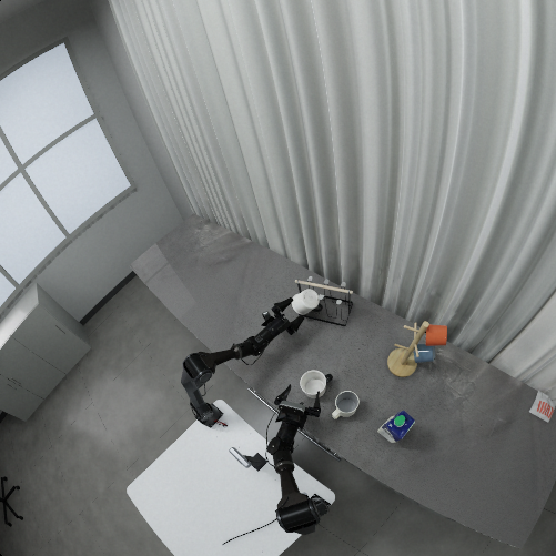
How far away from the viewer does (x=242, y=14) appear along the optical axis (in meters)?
0.586

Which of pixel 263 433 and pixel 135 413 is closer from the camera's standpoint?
pixel 263 433

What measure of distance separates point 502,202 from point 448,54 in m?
0.393

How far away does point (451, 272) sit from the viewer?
831 millimetres

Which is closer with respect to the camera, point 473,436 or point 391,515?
point 473,436

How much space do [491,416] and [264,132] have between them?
143.0cm

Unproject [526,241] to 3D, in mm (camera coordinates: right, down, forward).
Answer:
(683, -100, 518)

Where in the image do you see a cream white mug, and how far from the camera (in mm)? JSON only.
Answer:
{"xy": [350, 405], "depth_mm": 921}

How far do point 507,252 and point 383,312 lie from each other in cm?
64.0

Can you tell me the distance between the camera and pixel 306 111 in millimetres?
764

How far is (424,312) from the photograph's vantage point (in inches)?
43.20

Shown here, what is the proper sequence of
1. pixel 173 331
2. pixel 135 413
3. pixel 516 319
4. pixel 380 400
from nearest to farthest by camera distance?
1. pixel 516 319
2. pixel 380 400
3. pixel 135 413
4. pixel 173 331

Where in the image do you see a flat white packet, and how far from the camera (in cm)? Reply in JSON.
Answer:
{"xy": [544, 408], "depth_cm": 62.9}

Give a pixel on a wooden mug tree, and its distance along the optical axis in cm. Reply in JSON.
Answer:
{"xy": [400, 369], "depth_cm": 95.5}

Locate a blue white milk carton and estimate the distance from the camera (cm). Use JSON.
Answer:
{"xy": [398, 427], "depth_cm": 67.1}

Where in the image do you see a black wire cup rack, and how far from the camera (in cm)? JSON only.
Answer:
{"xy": [351, 292], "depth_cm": 104.9}

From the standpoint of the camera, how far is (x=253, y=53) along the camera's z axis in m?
0.702

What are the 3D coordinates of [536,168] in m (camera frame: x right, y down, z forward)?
(0.623, -0.265, 0.401)

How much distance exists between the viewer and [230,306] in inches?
53.12

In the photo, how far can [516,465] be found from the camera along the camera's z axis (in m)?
0.561

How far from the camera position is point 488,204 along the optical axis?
1.794 ft

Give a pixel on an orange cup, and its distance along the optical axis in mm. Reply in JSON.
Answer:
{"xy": [437, 334], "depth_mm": 725}

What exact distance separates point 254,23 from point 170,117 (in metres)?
0.891
